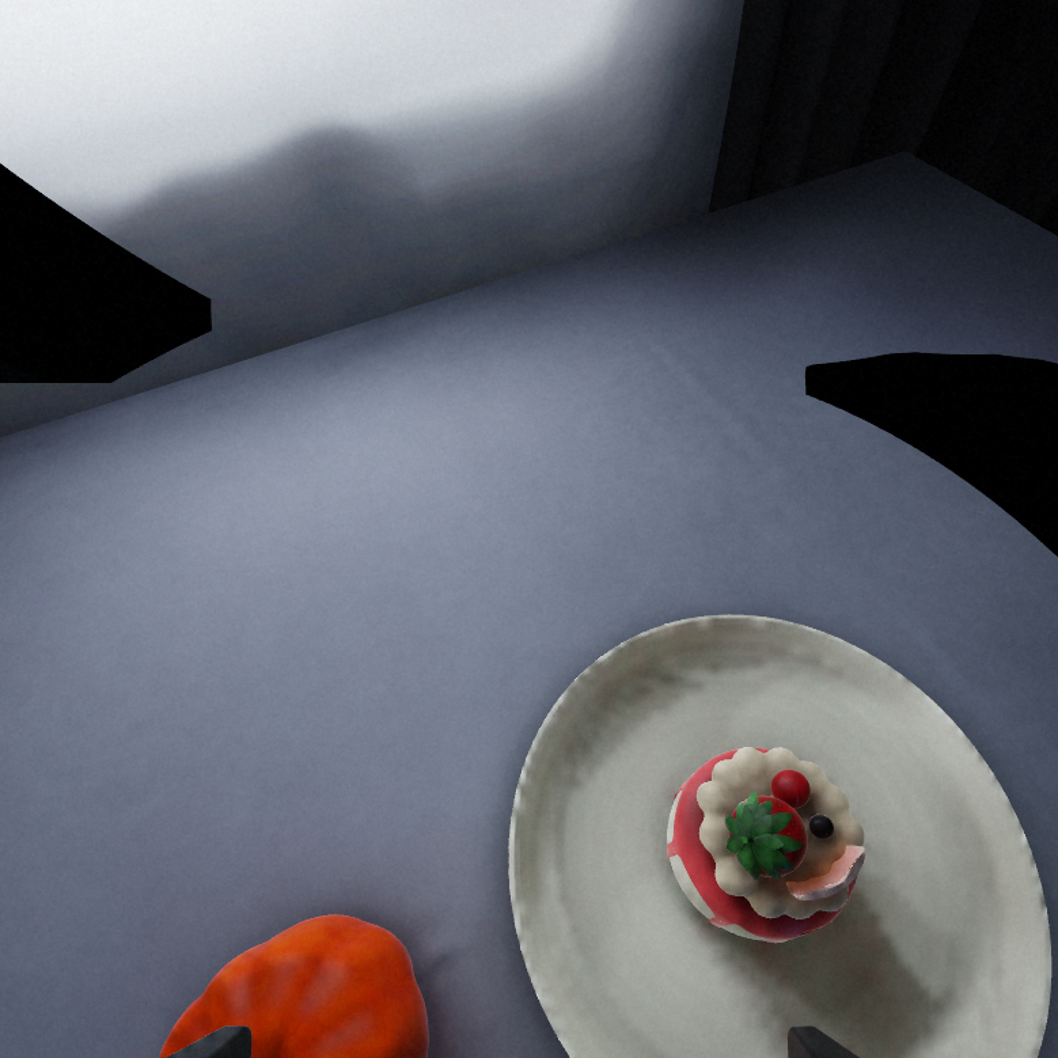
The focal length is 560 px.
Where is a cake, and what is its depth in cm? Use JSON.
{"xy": [740, 833], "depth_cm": 18.0}
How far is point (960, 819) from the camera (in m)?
0.231
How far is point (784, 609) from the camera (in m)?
0.298
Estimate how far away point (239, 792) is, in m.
0.253
